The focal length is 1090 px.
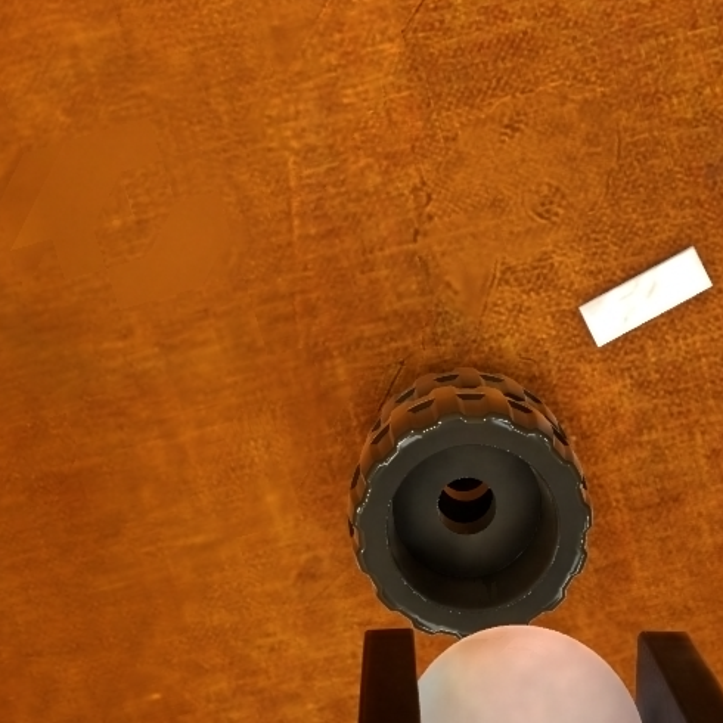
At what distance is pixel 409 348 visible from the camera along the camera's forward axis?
31.7cm

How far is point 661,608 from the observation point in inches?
12.91

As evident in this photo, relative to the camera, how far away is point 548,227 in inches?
12.24

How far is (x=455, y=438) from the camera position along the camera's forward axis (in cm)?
25.6

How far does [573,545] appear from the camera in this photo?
0.850 ft

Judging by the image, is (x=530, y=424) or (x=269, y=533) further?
(x=269, y=533)

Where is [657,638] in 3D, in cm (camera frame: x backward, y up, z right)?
(-15.3, -3.9, 4.2)

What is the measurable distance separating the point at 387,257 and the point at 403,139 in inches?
1.33

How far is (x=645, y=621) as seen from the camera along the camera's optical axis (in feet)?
1.078

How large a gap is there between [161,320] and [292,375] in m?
0.041

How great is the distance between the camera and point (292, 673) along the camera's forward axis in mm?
334

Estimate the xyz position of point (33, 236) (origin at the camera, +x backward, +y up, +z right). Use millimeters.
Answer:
(-316, 36, -95)

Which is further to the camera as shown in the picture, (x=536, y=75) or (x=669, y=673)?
(x=536, y=75)

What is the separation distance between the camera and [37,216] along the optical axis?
315mm

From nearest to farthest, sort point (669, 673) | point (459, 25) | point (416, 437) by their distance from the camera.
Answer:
1. point (669, 673)
2. point (416, 437)
3. point (459, 25)

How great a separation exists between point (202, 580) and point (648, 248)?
6.50 inches
